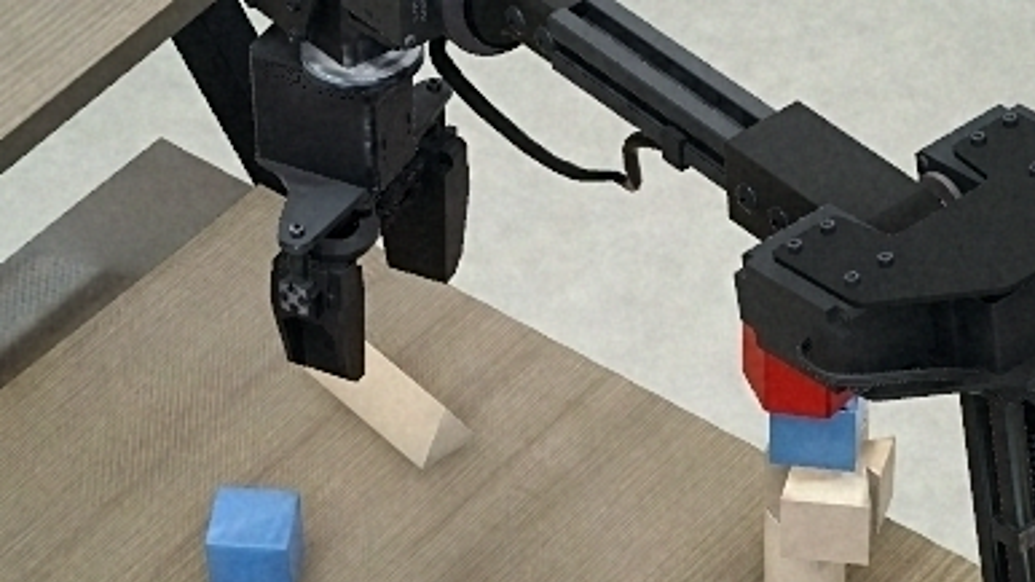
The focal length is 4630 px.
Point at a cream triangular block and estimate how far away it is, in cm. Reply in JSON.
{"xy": [392, 414], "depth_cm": 174.9}
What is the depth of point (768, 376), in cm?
159.2
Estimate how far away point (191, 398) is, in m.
1.77
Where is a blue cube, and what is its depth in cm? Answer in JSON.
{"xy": [256, 567], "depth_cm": 167.8}
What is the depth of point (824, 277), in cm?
124.4
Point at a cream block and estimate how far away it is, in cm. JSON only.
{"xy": [859, 502], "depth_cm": 161.7}
